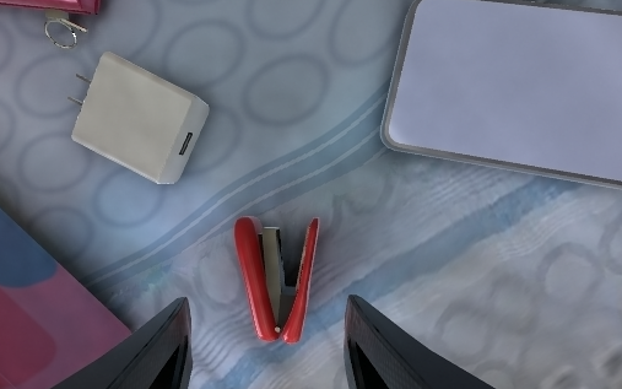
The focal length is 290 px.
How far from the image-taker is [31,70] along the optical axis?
0.152 m

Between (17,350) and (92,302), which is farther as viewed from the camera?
(92,302)

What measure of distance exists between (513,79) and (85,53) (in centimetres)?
22.6

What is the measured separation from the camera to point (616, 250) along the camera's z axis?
16.4 cm

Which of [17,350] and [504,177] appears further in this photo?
[504,177]

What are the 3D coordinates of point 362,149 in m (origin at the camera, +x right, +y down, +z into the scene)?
(0.026, -0.024, 0.168)

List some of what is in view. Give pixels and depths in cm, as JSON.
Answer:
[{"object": "red small stapler", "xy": [265, 254], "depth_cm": 14.1}, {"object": "white charger plug", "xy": [142, 129], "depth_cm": 13.2}, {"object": "phone", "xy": [452, 54], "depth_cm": 15.1}]

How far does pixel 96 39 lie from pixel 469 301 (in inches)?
9.93

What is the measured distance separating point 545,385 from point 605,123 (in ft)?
0.449

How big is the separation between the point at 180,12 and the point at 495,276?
222 mm

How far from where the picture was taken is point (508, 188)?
16.3 cm

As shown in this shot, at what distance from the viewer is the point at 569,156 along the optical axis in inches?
6.01

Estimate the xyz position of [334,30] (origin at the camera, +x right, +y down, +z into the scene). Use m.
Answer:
(0.009, -0.087, 0.161)

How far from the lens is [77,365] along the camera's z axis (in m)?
0.113

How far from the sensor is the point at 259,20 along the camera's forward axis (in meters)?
0.158

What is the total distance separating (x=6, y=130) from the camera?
0.153 meters

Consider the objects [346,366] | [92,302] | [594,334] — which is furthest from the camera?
[594,334]

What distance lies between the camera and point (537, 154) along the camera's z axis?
15.3 cm
